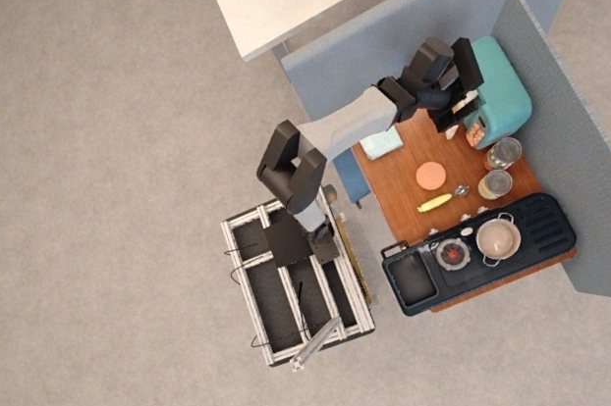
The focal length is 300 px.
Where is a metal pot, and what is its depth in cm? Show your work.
Location: (503, 240)
Opposite edges: (487, 221), (508, 256)
Size in pixels = sqrt((508 - 487)**2 + (256 - 221)**2) = 41 px
Physical size ~ 9.9 cm
Depth = focal length * physical size / size in pixels = 300 * 9.9 / 41 = 72.4 cm
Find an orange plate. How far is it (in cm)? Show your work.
Location: (425, 176)
Opposite edges: (416, 175), (445, 175)
Size in pixels = 445 - 416 = 29 px
Physical size ~ 8.0 cm
Depth = focal length * physical size / size in pixels = 300 * 8.0 / 29 = 82.8 cm
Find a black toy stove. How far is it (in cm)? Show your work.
Location: (434, 264)
Opposite edges: (390, 285), (564, 213)
Size in pixels = sqrt((564 - 390)**2 + (285 - 213)**2) = 188 px
Physical size ~ 47.1 cm
Depth = focal length * physical size / size in pixels = 300 * 47.1 / 188 = 75.2 cm
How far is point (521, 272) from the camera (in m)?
0.796
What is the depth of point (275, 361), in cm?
92.9
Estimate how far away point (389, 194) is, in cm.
87.0
